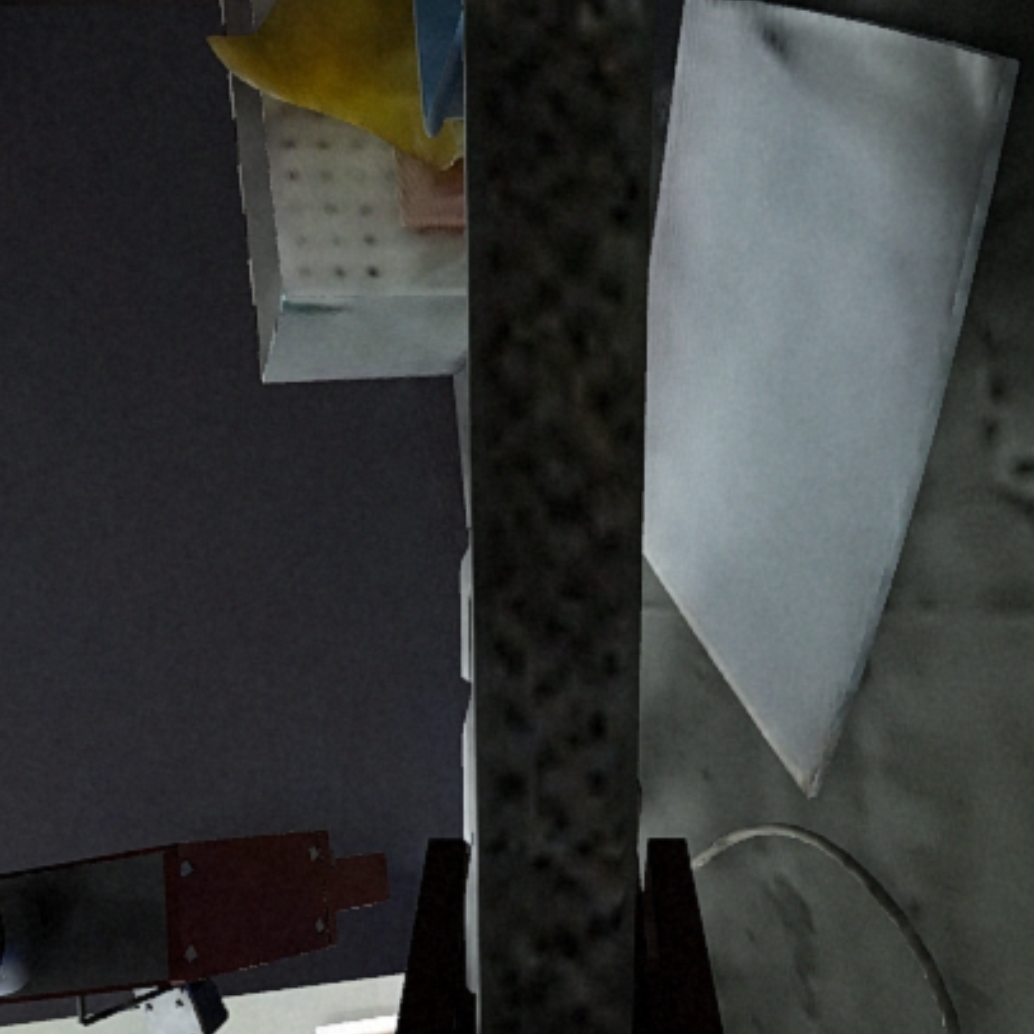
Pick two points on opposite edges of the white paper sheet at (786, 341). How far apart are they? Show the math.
Physical span ≈ 19.4 cm
Endpoints: (718, 668), (855, 18)
Span in the image = √((855 − 718)² + (668 − 18)²) = 664 px
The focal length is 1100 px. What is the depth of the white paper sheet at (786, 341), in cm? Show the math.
Distance = focal length × physical span ÷ span in the image = 1100 × 19.4 ÷ 664 = 32.1 cm
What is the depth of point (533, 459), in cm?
8.4
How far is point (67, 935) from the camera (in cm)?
37.4
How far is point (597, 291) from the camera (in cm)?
8.4
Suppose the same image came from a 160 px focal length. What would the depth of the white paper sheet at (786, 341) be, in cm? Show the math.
Distance = focal length × physical span ÷ span in the image = 160 × 19.4 ÷ 664 = 4.7 cm
